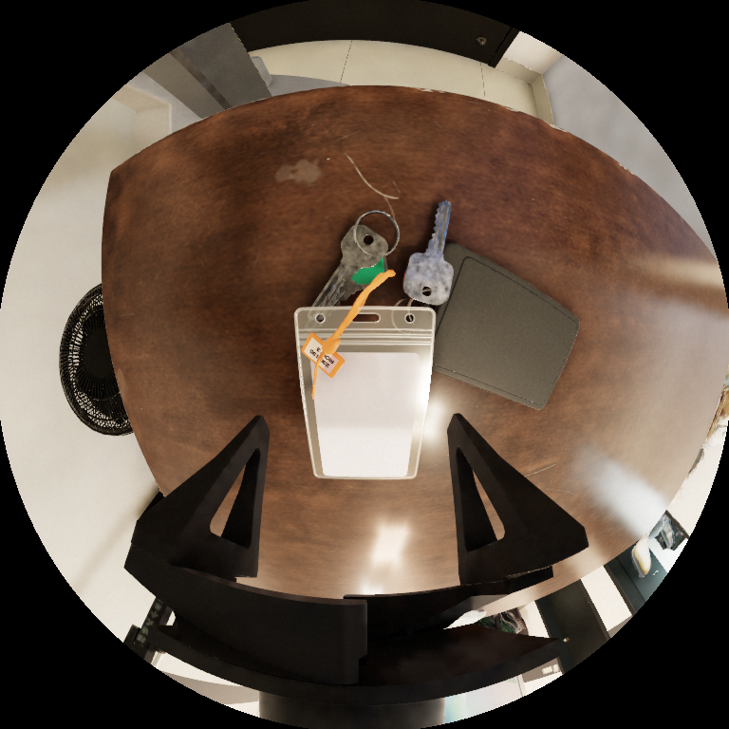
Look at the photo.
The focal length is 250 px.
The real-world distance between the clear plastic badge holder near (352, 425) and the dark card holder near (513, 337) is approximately 101 mm.
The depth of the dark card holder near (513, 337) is 121 mm.
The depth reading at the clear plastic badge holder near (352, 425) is 137 mm.
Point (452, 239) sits 113 mm from the camera.
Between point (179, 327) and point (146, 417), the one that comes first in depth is point (179, 327).
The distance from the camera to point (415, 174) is 102 mm.
